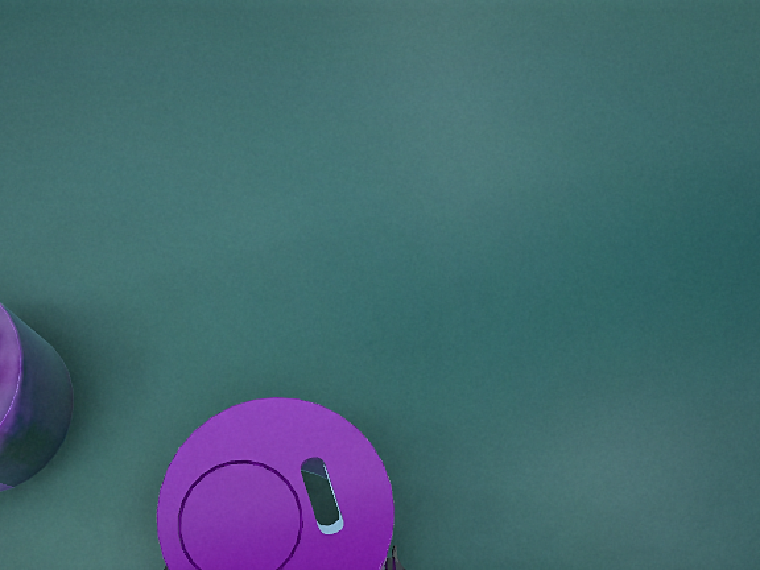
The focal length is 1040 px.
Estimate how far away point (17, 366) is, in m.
0.14
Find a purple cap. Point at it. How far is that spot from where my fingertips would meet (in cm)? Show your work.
Where the fingertips would meet: pixel (283, 527), depth ≈ 14.1 cm
Purple cap: pixel (227, 463), depth ≈ 12.2 cm
Ahead = object depth - fingertip depth = 12.2 - 14.1 = -1.9 cm
Right of the fingertips ≈ -0.6 cm
Down from the fingertips ≈ -1.2 cm
Distance = √(ahead² + right² + down²) = √((-1.9)² + (-0.6)² + (-1.2)²) = 2.3 cm
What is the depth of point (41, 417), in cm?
14.8
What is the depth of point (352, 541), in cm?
11.8
